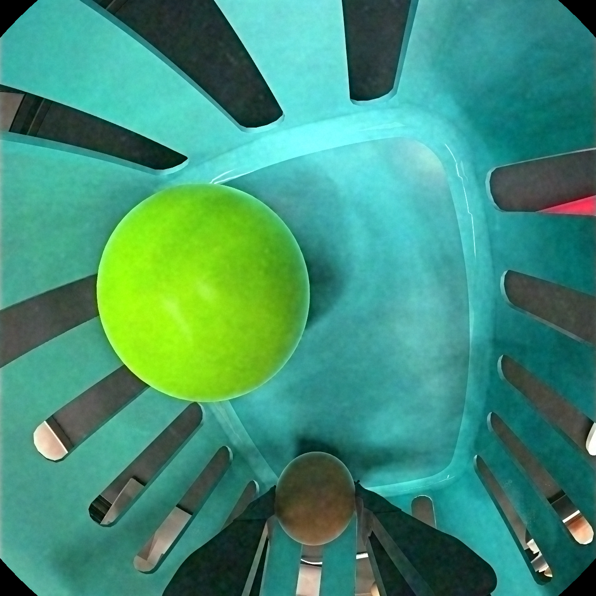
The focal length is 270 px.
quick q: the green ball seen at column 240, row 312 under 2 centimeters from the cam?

no

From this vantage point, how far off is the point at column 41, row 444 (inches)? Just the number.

6.1

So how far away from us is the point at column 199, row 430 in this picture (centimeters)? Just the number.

10.2

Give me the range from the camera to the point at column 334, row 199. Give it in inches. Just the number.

3.0

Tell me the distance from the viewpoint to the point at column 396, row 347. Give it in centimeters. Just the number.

9.0

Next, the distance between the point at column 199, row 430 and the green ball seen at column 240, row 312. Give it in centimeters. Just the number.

8.5

